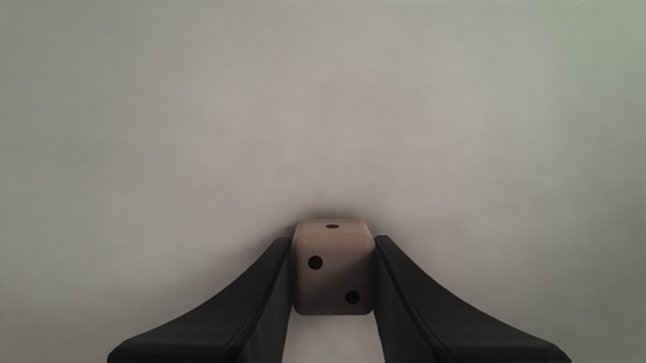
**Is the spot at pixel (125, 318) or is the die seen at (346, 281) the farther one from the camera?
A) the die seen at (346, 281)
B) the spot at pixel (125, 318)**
B) the spot at pixel (125, 318)

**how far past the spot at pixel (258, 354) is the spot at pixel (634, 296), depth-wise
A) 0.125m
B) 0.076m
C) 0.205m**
B) 0.076m

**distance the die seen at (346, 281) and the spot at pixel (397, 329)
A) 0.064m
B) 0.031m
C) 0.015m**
B) 0.031m

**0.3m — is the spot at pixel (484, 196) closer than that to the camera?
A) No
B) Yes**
B) Yes

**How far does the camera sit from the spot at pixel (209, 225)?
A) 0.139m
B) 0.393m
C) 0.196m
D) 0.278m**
A) 0.139m

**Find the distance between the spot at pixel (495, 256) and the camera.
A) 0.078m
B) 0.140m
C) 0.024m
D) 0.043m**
B) 0.140m

